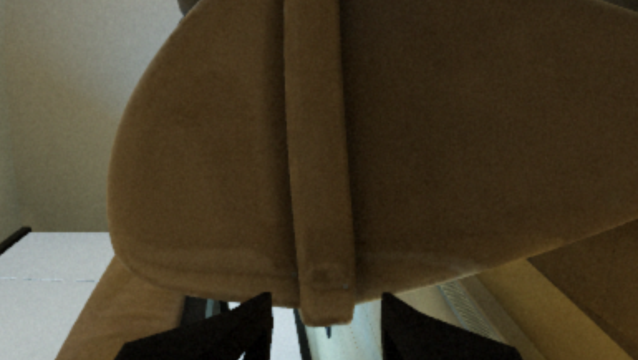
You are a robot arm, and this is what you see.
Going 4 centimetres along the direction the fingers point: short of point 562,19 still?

Yes.

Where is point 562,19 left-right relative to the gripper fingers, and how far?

Right: 12.2 centimetres.

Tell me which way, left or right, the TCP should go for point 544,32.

Right.

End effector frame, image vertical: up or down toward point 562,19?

Up.

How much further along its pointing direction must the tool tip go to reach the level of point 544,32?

Approx. 8.8 centimetres.

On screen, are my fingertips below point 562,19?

Yes.

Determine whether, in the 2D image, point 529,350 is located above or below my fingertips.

Below.

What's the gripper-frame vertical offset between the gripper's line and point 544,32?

Up: 9.5 centimetres.

